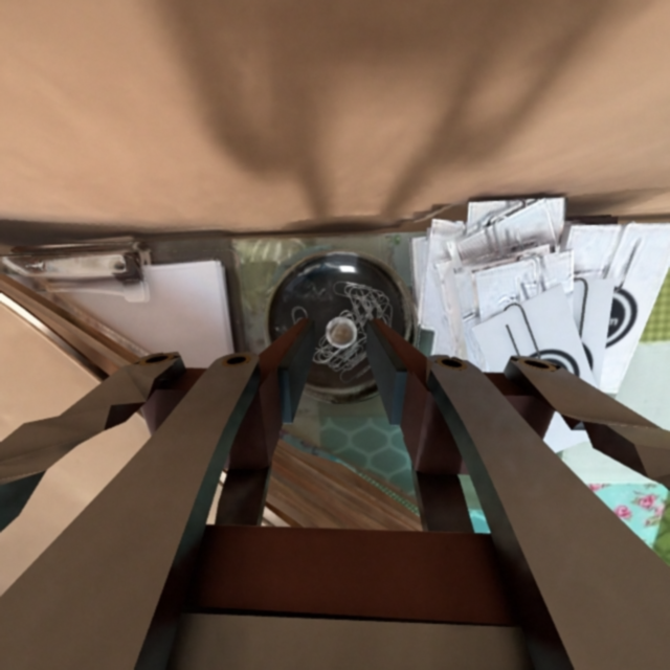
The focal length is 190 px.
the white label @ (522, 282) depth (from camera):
9.7 cm
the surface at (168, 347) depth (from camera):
13.1 cm
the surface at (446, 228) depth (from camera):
10.2 cm
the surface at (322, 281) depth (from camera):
12.2 cm
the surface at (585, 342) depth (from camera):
10.3 cm
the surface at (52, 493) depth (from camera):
10.6 cm
